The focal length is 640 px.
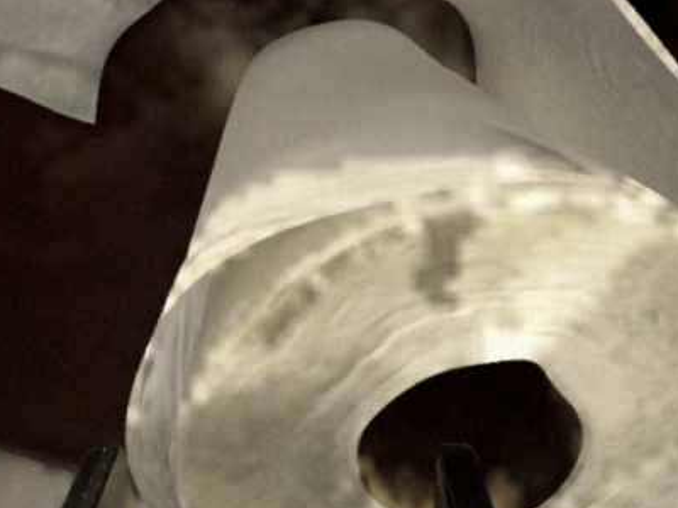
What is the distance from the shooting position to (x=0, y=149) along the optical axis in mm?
373

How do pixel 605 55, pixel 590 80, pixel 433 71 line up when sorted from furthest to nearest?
pixel 433 71
pixel 590 80
pixel 605 55

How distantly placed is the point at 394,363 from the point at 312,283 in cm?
2.1

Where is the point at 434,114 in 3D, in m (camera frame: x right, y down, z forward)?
(0.022, -0.033, 0.151)

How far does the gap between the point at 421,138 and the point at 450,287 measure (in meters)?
0.04

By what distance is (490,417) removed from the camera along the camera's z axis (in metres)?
0.16

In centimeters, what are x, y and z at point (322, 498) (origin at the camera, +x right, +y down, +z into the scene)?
(-0.3, 5.0, 13.0)

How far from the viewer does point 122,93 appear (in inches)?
14.31

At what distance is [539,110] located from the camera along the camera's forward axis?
0.26 metres

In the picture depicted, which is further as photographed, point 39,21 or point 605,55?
point 39,21

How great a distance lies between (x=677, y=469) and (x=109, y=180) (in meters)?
0.34

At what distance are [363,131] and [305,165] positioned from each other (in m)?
0.02

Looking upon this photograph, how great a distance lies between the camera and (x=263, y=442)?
0.12 m

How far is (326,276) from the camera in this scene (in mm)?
107

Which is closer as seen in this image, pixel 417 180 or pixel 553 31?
pixel 417 180

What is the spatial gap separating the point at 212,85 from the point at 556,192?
0.972ft

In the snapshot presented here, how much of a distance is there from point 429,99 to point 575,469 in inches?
3.66

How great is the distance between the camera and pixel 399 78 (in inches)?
7.47

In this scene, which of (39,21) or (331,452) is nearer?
(331,452)

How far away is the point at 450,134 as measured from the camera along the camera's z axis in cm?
13.4

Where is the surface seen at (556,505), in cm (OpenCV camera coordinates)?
(4.4, 5.1, 13.2)

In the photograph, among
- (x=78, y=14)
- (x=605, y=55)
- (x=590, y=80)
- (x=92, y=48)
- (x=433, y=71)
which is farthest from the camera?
(x=92, y=48)

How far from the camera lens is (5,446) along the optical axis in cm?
47.2
